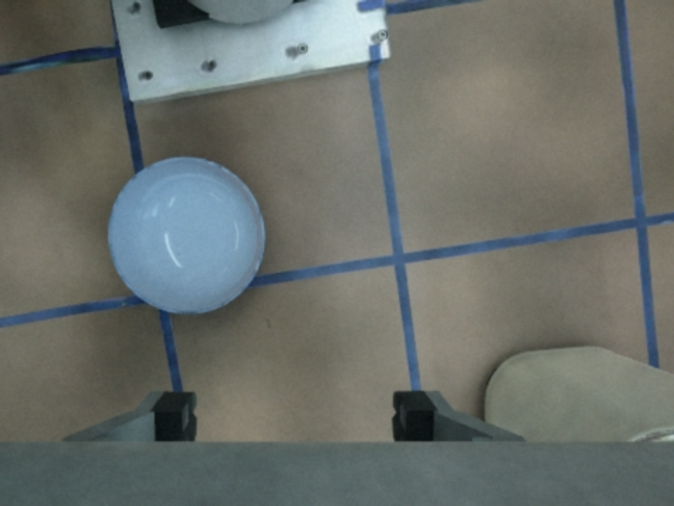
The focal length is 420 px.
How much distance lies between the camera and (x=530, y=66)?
1.384 ft

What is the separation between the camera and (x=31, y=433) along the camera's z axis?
399 mm

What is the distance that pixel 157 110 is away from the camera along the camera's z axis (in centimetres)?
39.0

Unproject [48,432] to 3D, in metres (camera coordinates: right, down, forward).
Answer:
(-0.297, 0.184, 0.401)

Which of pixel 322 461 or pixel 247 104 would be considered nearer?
pixel 322 461

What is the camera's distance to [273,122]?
1.318ft

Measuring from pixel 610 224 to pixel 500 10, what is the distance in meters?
0.234

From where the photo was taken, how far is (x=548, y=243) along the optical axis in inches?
17.15

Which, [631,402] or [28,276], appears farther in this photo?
[28,276]

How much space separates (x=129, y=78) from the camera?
0.372 m

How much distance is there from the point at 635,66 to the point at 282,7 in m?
0.343

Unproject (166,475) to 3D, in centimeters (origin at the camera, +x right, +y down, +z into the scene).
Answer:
(-3.2, 4.2, 7.5)

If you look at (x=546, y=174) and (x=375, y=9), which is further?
(x=546, y=174)

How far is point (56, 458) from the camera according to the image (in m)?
0.078

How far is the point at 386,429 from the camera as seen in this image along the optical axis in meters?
0.433

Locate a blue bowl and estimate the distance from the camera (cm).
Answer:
[157, 242], 38.9 cm

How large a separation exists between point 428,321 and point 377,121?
204mm

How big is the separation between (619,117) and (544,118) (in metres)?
0.074
